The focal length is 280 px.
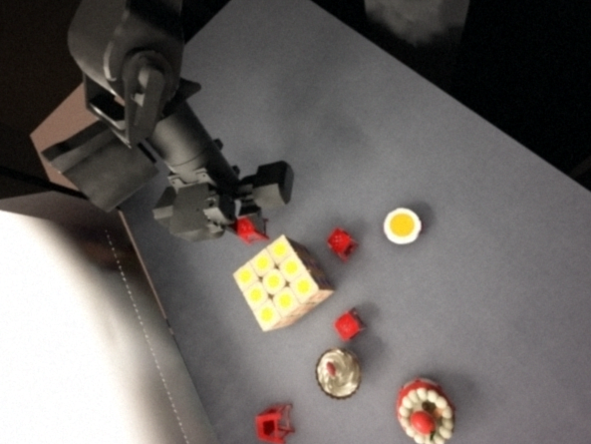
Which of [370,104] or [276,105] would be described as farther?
[276,105]

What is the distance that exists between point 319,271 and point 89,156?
284 mm

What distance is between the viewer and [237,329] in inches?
17.63

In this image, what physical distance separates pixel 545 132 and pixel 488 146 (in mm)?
970

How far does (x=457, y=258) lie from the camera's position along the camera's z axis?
35.3 cm

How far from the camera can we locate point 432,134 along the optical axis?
410 millimetres

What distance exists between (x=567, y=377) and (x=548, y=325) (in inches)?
2.24

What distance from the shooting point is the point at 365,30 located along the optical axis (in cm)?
142.7

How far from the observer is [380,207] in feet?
1.35

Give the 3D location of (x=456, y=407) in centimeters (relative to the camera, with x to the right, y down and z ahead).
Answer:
(20.0, 22.8, 31.3)

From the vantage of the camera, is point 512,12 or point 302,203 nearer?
point 302,203

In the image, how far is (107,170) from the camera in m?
0.26

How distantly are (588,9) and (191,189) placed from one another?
1753 millimetres

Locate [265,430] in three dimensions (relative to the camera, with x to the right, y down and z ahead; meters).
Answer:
(-0.037, 0.285, 0.378)

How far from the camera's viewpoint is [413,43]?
20.24 inches

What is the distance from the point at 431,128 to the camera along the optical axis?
16.26 inches

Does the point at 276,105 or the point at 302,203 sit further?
the point at 276,105
